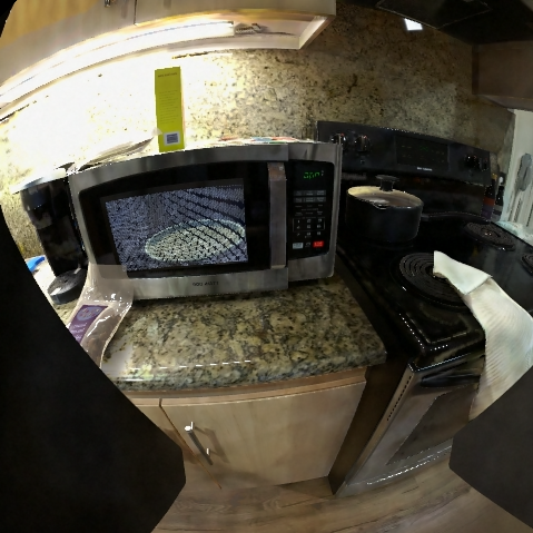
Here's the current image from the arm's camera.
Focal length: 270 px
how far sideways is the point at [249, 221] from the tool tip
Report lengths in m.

left 0.068 m

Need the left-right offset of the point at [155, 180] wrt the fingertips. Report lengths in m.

left 0.213 m

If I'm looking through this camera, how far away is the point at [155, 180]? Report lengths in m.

0.366 m

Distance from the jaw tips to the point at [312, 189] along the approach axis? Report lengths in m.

0.353 m

